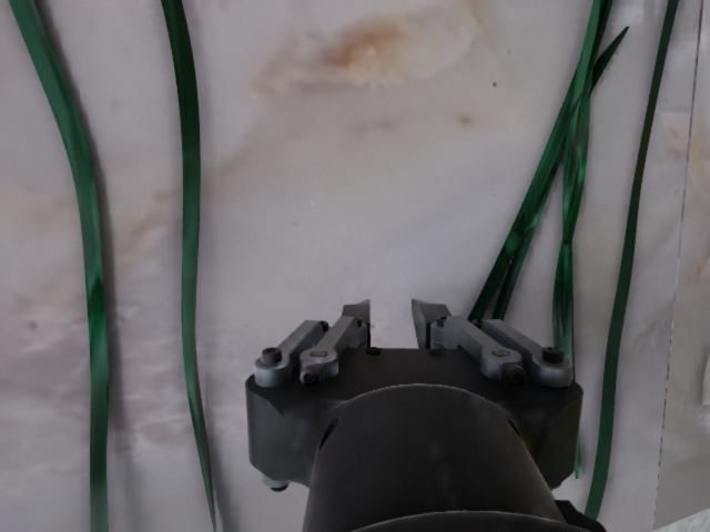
How far is the surface at (44, 17) from where the picture was taken?
1) 0.199 m
2) 0.121 m
Answer:
1
Depth of the surface at (584, 134) from the viewer?
1) 0.298 m
2) 0.463 m
3) 0.191 m
Answer:
1
Range to the green strip near (584, 130)?
1) 0.607 m
2) 0.297 m
Answer:
2
How much extra depth does the surface at (651, 239) have over the surface at (539, 514)?
1) 0.165 m
2) 0.099 m
3) 0.277 m
4) 0.465 m
Answer:
3
